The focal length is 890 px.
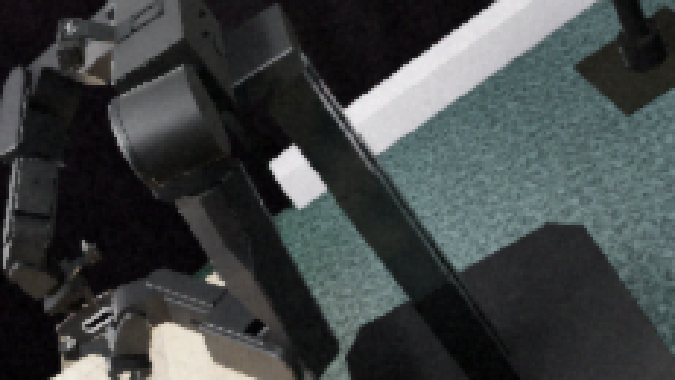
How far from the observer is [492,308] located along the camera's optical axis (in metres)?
1.889

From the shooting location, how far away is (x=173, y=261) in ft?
9.566

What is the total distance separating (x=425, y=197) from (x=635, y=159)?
0.613 m

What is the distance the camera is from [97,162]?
8.715 feet

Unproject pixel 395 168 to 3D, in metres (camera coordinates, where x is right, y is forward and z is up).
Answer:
(0.182, 2.806, 0.068)

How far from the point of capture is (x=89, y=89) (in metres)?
2.548

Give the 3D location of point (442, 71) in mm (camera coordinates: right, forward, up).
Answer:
(330, 2822, 372)

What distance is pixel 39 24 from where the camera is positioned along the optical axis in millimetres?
2403

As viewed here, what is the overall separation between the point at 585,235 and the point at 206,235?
1038 mm

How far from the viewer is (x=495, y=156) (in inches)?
102.55

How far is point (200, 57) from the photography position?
1125 millimetres

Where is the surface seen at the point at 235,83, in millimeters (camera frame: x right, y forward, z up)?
(-139, 1209, 144)

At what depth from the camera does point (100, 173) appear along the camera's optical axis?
268.0 cm

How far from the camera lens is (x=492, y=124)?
2.712 meters
